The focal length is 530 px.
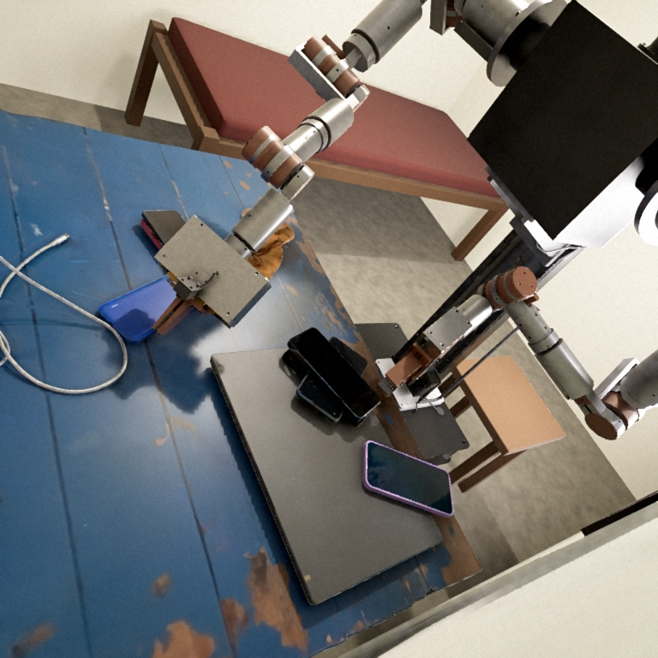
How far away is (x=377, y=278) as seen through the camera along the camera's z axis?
103.49 inches

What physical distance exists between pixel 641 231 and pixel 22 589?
934mm

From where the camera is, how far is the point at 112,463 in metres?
0.633

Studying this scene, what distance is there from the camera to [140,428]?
67.9 cm

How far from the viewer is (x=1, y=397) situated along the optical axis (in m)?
0.619

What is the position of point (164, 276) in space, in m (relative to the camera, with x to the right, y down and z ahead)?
(-0.266, -0.085, 0.857)

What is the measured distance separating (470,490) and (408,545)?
1.367m

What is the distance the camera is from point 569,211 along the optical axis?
34.82 inches

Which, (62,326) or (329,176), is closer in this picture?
(62,326)

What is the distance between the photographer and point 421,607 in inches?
62.54

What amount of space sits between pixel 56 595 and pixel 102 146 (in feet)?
2.589

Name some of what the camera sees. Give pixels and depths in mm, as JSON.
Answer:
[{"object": "grey rectangular slab", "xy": [307, 458], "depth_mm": 750}, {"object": "phone", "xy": [397, 479], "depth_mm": 799}, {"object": "white charging cable", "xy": [68, 302], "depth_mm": 716}]

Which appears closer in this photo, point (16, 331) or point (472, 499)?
point (16, 331)

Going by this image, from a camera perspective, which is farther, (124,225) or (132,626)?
(124,225)

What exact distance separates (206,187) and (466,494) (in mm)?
1485

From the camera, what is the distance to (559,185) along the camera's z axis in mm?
897

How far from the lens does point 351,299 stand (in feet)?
7.916

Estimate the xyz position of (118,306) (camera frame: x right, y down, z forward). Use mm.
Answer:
(-306, -33, 773)
